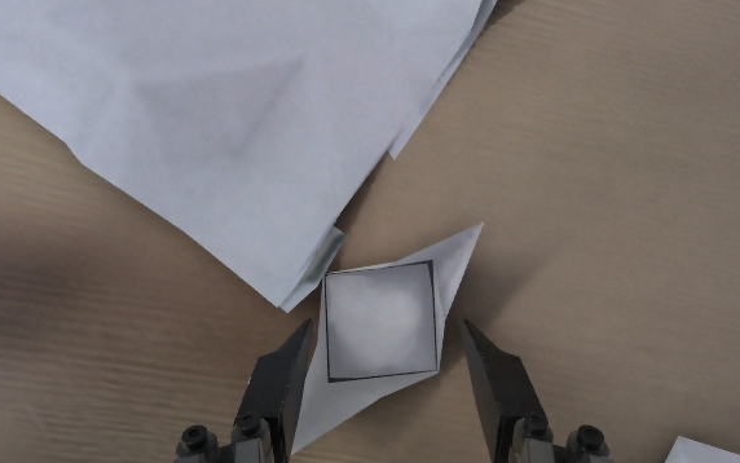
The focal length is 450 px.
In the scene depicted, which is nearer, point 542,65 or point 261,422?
point 261,422

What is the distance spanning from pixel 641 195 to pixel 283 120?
163 mm

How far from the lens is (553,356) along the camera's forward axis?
0.198m

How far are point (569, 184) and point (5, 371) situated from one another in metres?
0.264

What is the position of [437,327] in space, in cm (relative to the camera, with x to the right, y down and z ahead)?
(2.9, 4.1, 19.1)

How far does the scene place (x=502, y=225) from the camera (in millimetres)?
200

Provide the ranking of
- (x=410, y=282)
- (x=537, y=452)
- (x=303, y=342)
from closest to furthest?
(x=537, y=452) → (x=303, y=342) → (x=410, y=282)

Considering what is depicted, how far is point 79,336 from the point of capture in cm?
20.1

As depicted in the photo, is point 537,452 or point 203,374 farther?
point 203,374

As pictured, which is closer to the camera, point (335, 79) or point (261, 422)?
point (261, 422)

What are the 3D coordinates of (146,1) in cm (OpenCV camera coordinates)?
(-9.3, -9.6, 18.9)

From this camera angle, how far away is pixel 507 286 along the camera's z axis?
0.653 ft

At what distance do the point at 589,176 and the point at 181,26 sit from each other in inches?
7.34

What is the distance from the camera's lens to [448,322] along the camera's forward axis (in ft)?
0.652

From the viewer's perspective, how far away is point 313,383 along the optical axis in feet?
0.579

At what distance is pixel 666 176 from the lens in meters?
0.200

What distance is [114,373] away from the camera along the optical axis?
0.200 m

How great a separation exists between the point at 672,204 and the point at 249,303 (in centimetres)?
19.5

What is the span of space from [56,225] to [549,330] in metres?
0.225

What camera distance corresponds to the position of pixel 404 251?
0.200 metres

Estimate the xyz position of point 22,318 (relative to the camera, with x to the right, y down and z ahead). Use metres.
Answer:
(-0.154, 0.039, 0.201)

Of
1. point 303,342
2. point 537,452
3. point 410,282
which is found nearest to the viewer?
point 537,452

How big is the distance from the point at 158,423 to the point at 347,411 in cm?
9.1
